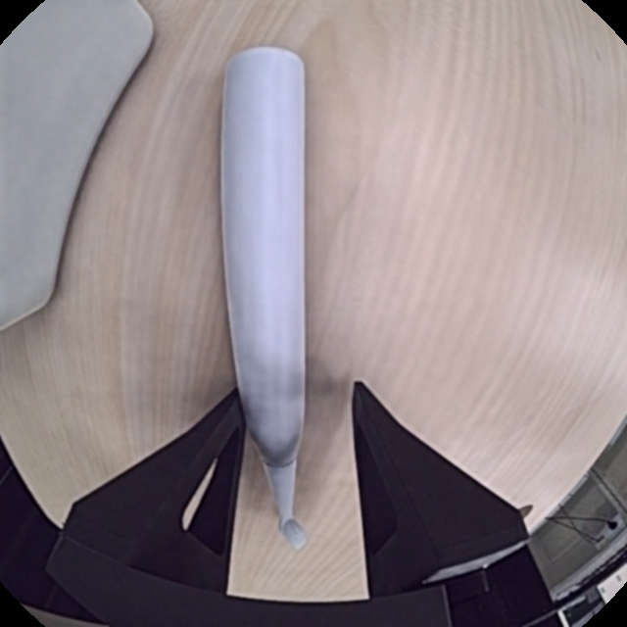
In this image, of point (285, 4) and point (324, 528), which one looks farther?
point (324, 528)

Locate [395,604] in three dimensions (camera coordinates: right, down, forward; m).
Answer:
(0.012, 0.042, 0.024)

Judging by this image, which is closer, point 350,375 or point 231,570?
point 350,375

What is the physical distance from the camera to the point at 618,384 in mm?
129

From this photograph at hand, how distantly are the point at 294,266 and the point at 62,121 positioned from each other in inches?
3.76

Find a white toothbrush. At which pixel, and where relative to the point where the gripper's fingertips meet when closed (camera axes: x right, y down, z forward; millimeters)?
(263, 82), offset (-7, -93, -49)

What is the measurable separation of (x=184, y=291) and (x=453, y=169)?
0.11 metres

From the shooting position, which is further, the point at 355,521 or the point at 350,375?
the point at 355,521

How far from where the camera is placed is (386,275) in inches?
3.95

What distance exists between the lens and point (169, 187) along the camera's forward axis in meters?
0.09

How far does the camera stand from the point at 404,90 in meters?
0.08

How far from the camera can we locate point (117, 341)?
107 mm

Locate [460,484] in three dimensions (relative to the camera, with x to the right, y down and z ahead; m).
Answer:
(0.029, 0.033, 0.043)

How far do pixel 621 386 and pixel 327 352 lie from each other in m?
0.26

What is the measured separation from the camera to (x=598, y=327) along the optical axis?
0.11 m

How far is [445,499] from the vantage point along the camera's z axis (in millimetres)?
40

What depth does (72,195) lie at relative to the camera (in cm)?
7.9

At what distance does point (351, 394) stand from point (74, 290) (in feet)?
0.44
